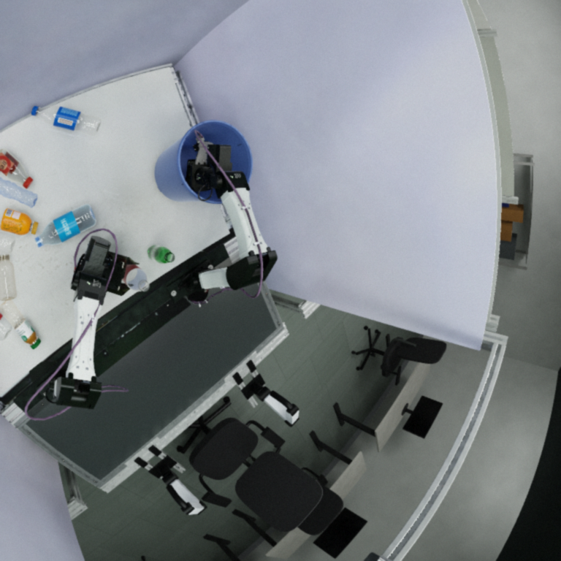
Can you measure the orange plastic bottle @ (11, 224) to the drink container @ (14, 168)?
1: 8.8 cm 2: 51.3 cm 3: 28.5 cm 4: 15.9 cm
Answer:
4
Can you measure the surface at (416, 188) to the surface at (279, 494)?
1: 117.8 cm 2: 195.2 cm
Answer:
2
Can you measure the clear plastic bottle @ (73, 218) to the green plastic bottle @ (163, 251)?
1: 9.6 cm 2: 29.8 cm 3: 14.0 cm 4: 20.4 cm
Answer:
2
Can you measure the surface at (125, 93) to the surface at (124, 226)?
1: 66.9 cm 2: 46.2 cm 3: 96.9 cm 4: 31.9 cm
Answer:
2
